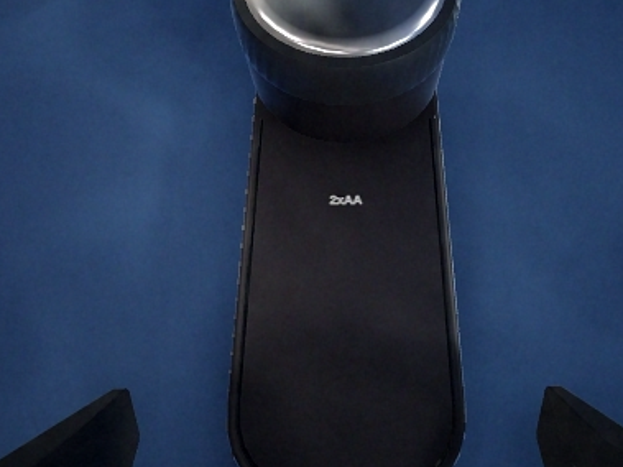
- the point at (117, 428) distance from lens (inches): 4
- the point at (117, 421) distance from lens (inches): 4
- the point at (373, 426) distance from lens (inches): 4
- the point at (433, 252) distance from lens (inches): 5
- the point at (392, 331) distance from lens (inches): 5
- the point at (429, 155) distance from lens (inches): 5
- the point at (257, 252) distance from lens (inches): 5
